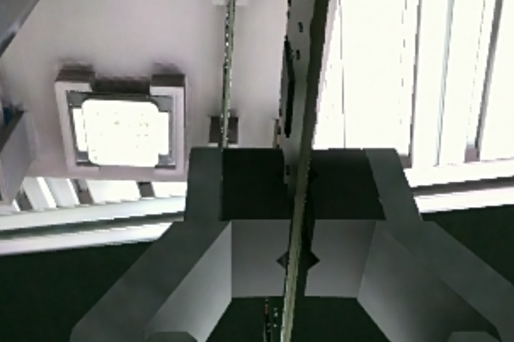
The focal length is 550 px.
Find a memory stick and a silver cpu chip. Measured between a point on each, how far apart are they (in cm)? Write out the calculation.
Memory stick: pixel (230, 45), depth ≈ 24.4 cm
Silver cpu chip: pixel (143, 130), depth ≈ 29.0 cm
Difference across the image ≈ 5.9 cm
Depth difference = 29.0 - 24.4 = 4.6 cm
Distance = √(difference across the image² + depth difference²) = √(5.9² + 4.6²) = 7.5 cm
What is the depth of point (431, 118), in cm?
31.2
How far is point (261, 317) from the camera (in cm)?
178.0
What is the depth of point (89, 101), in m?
0.280
